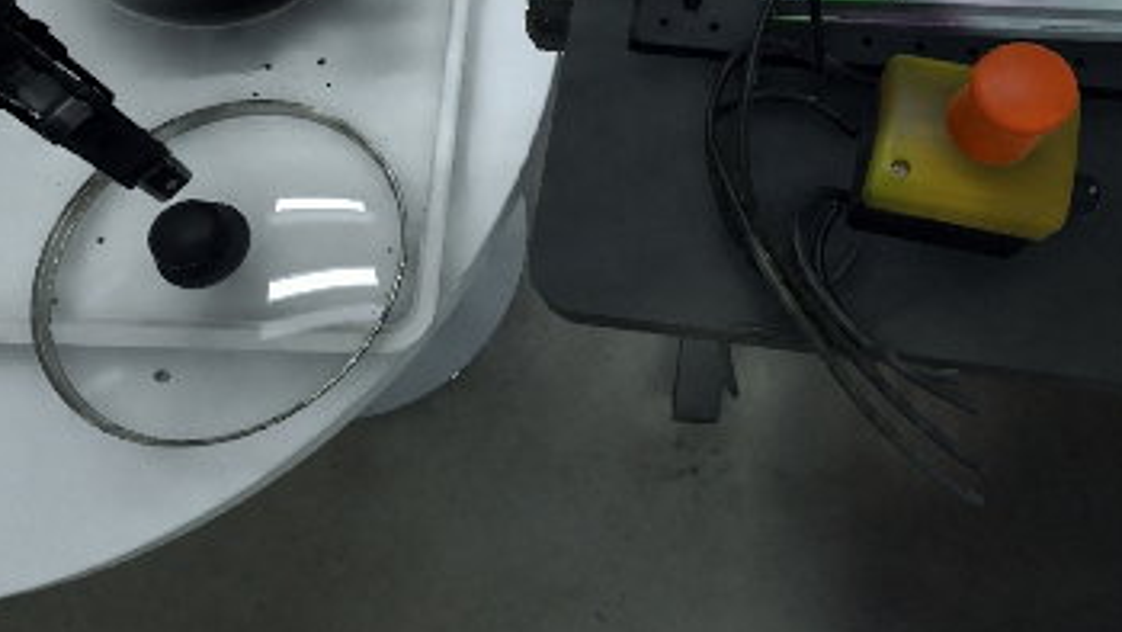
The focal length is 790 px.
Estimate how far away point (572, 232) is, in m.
0.39
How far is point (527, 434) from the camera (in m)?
1.21
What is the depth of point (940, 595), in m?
1.13
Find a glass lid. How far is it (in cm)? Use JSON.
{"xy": [149, 341], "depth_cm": 48.3}
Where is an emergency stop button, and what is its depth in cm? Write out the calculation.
Location: (1001, 104)
Endpoints: (974, 67), (1041, 134)
Apparent size = sqrt((1041 - 974)^2 + (134 - 67)^2) = 95 px
Actual size ≈ 3.4 cm
Depth = focal length * actual size / apparent size = 790 * 3.4 / 95 = 28.3 cm
